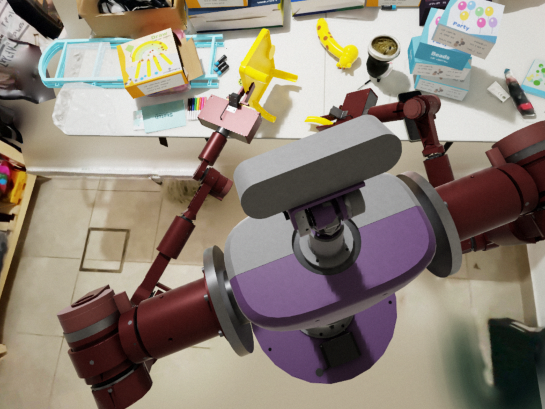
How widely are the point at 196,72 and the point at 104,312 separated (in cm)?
87.9

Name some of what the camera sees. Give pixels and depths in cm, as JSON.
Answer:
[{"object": "open toy box", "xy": [149, 73], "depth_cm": 113.1}, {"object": "blue party box", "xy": [478, 26], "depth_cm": 92.7}]

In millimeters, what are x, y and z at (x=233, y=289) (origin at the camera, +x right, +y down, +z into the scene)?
(-53, 113, 484)

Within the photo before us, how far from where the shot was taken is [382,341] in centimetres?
131.3

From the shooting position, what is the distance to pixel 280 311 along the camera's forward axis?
0.46m

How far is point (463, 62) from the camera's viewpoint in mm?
1002

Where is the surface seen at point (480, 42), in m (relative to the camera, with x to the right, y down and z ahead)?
(0.532, -0.415, 0.926)

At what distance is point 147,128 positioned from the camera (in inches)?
47.48

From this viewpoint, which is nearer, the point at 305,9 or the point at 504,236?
the point at 504,236

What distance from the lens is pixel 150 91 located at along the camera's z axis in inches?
46.13

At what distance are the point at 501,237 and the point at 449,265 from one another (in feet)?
1.02

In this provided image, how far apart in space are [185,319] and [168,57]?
0.90 m

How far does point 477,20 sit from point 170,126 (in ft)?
3.06

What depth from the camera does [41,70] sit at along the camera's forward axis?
131.2cm

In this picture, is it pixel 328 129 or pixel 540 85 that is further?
pixel 540 85

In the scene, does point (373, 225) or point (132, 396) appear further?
point (132, 396)

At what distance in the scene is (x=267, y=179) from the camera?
1.034ft

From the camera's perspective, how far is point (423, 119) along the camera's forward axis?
91.4 cm
